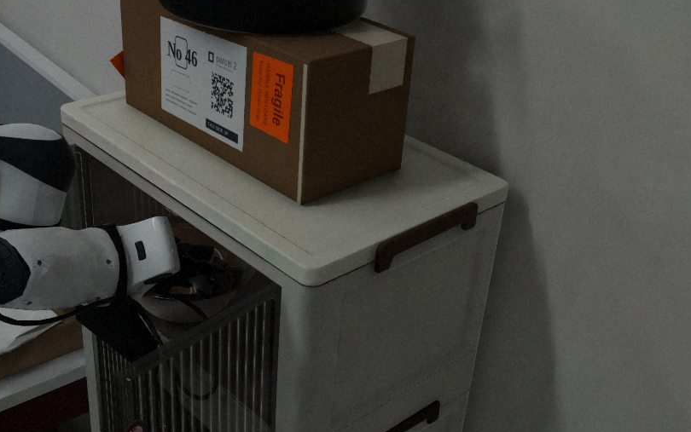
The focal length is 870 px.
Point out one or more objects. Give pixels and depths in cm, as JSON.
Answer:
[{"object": "cardboard box", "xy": [299, 92], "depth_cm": 83.3}]

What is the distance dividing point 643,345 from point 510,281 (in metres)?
0.178

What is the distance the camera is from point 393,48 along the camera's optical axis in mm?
886

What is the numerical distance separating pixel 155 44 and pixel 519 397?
605mm

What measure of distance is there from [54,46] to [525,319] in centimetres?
134.9

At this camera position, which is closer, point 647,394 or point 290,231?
point 290,231

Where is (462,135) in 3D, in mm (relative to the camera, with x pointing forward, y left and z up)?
(1037, -138, 94)

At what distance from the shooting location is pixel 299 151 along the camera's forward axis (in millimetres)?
859

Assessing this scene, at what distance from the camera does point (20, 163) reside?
89.2cm

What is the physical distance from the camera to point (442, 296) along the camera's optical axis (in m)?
0.963

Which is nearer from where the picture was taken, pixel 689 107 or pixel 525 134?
pixel 689 107

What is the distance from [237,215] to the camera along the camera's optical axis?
2.811 feet

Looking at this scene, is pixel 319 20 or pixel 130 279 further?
pixel 130 279

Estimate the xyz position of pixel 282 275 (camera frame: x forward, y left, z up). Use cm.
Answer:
(81.2, 5.8, -5.6)

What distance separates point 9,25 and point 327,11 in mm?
1511

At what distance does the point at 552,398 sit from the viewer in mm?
1032

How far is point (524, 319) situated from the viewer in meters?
1.035

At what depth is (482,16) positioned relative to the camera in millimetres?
968
